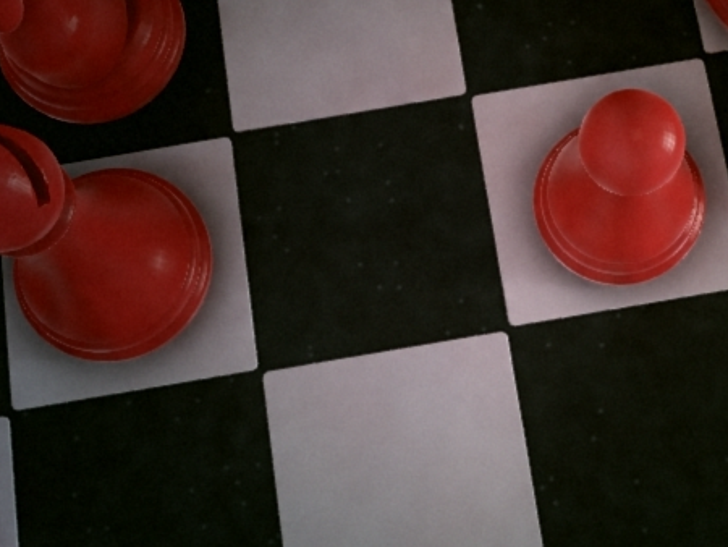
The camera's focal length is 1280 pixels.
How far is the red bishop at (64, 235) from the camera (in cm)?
10.9
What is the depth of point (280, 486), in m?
0.108
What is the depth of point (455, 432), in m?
0.109
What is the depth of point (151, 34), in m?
0.113
